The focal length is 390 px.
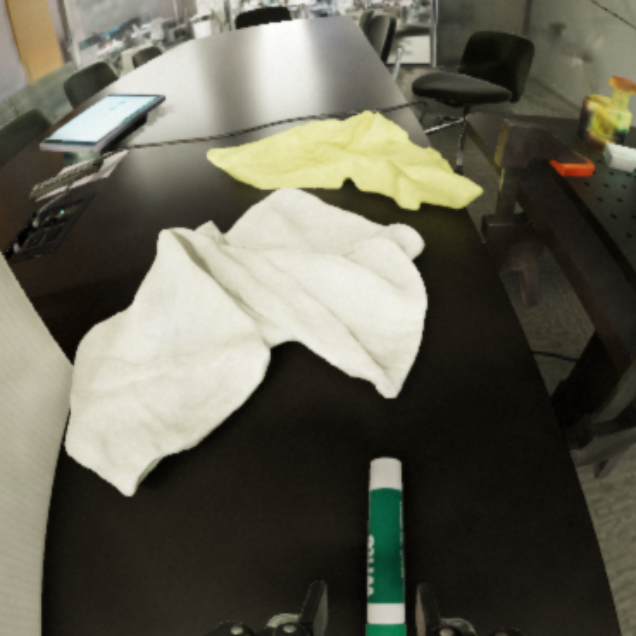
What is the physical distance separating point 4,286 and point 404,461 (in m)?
0.29

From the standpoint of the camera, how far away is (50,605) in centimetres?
17.9

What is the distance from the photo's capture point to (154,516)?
0.22 metres

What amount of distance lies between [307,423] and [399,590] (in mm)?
122

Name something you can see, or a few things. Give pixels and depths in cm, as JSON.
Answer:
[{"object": "green marker", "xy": [392, 519], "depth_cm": 18.5}, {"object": "emergency stop box", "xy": [605, 119], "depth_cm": 32.6}, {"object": "white towel", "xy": [295, 293], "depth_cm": 29.8}, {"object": "tablet", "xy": [92, 137], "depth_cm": 66.5}, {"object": "yellow towel", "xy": [380, 161], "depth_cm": 40.5}]

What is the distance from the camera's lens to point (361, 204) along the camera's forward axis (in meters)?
0.42

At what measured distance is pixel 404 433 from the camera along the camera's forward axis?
0.24 metres

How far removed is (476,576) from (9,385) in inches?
12.23

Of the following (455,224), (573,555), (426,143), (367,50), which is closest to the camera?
(573,555)

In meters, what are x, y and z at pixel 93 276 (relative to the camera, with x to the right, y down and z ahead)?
(-0.260, -0.047, 0.406)

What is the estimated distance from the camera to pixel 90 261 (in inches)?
16.93

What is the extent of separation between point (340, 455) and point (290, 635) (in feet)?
0.44

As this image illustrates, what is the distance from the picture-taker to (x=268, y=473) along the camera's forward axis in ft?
0.77

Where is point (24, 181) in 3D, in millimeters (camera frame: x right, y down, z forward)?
(-726, -319, 743)

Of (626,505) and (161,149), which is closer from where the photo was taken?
(161,149)

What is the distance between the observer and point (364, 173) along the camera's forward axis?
41.9cm

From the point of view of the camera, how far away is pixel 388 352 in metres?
0.26

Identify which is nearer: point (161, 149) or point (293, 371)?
point (293, 371)
